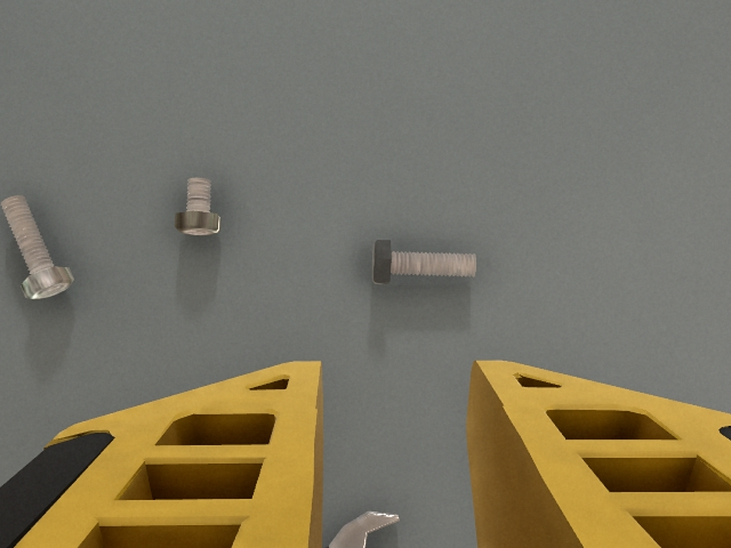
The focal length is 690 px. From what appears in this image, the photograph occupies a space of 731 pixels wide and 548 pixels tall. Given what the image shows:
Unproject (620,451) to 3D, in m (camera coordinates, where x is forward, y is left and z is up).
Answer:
(0.063, -0.023, -0.016)

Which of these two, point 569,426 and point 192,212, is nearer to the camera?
point 569,426

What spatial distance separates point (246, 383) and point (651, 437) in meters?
0.045

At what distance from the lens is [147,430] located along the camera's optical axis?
6.7 centimetres

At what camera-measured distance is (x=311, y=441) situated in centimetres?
6.5

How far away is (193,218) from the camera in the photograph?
0.538 feet

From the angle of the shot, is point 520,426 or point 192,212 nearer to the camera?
point 520,426

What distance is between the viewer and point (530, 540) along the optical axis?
0.200ft

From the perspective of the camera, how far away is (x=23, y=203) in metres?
0.168

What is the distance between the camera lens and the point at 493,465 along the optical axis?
0.264 feet

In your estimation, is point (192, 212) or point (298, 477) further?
point (192, 212)

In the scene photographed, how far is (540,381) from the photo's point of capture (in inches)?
3.34

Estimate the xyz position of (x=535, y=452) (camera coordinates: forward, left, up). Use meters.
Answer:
(0.062, -0.015, -0.016)

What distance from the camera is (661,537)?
53mm
